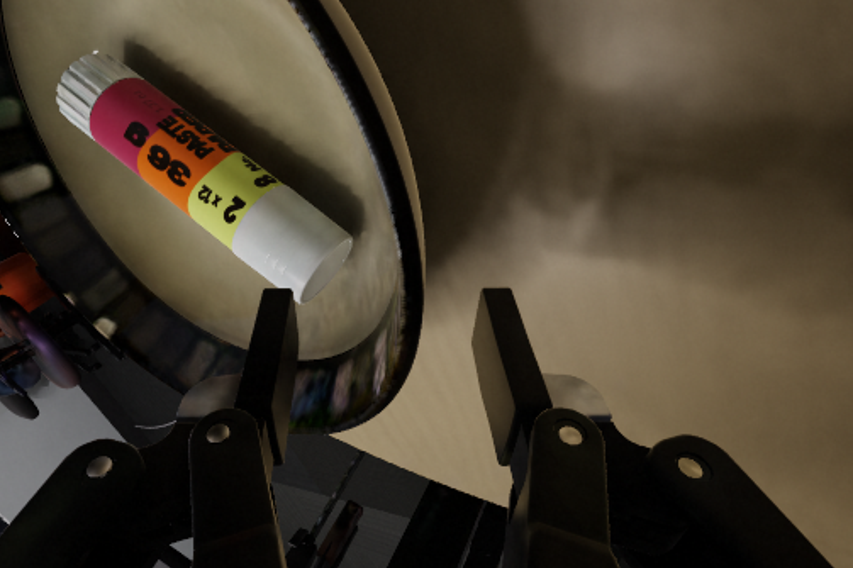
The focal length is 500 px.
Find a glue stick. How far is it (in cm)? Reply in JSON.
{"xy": [131, 109], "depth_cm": 16.8}
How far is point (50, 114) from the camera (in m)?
0.204
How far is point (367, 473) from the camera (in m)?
1.933
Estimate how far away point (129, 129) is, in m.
0.167
